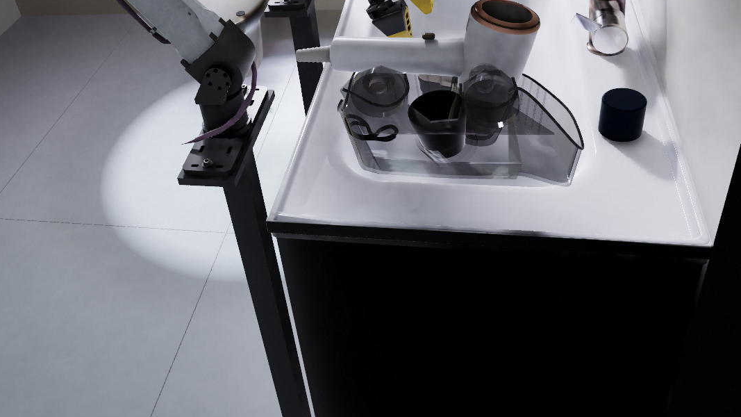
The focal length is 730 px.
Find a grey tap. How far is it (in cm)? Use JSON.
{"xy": [600, 24], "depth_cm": 100.9}
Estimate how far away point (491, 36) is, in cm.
75.3
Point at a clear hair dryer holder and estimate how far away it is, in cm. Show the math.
Position in the image: (501, 143)
Edge pixels: (338, 112), (579, 128)
Span in the image = sqrt((579 - 338)^2 + (128 - 112)^2) = 242 px
Physical span ≈ 25.2 cm
Depth = focal length * physical span / span in the image = 730 * 25.2 / 242 = 76.0 cm
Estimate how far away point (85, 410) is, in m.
1.632
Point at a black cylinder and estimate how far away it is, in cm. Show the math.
Position in the image: (615, 113)
Edge pixels: (617, 141), (626, 88)
Span in the image = sqrt((626 - 617)^2 + (141 - 88)^2) = 54 px
Physical span ≈ 6.9 cm
Depth = focal length * physical span / span in the image = 730 * 6.9 / 54 = 93.3 cm
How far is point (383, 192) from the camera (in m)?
0.907
